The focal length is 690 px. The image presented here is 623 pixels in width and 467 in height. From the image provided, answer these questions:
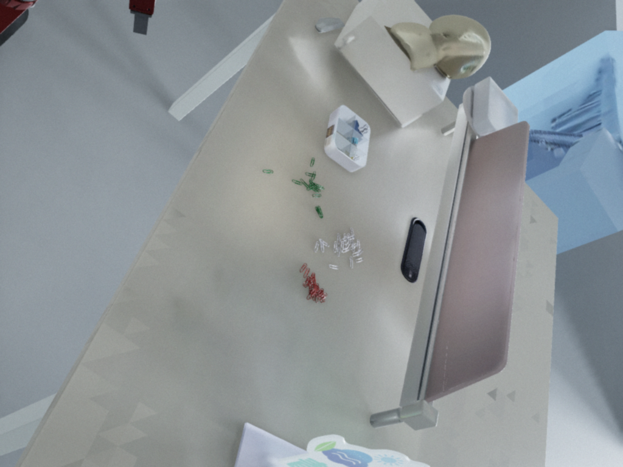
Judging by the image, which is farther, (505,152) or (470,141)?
(470,141)

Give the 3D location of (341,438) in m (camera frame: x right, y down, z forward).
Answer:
(0.047, 0.325, 1.100)

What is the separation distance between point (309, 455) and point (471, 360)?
0.392m

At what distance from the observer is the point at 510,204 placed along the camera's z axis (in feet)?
5.262

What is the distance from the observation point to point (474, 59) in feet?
6.389

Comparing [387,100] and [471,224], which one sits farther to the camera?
[387,100]

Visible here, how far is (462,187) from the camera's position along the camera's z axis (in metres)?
1.801

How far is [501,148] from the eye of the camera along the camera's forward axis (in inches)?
70.14

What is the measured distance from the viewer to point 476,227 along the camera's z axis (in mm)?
1645

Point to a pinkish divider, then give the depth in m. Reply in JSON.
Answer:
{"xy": [498, 183], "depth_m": 1.693}

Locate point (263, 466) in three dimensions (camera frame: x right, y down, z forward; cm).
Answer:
(-8.6, 41.5, 123.2)

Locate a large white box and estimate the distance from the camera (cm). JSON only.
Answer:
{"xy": [395, 82], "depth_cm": 187.3}

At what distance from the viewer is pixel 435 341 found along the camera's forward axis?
1.490 meters

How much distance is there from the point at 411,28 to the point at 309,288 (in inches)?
32.59

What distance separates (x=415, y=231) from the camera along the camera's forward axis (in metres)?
1.821

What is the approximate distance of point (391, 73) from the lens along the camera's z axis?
73.28 inches

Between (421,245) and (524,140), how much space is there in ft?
1.210

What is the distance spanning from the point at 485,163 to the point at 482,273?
15.41 inches

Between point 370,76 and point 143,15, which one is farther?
point 370,76
